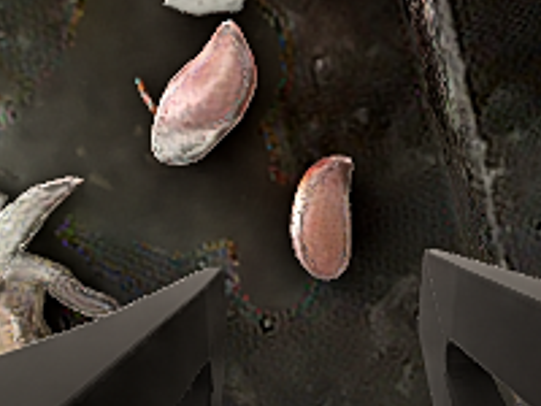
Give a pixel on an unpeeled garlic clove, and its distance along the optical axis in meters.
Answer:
(325,193), 0.116 meters

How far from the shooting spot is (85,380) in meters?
0.036

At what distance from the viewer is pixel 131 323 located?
5.0cm

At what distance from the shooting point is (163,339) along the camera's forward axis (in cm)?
5.0

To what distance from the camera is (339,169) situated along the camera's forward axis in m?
0.117

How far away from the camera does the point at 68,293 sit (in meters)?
0.133

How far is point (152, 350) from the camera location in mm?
47

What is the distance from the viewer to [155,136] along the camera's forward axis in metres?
0.116

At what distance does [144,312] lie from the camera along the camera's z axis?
0.054 m
